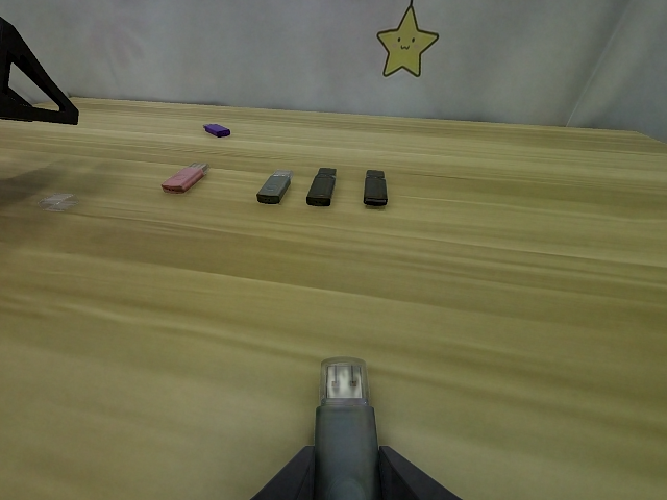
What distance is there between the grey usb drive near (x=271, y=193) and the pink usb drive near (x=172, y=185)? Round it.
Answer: 8 centimetres
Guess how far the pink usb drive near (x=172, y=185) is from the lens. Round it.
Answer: 22 centimetres
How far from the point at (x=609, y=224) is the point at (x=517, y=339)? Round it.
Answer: 15 centimetres
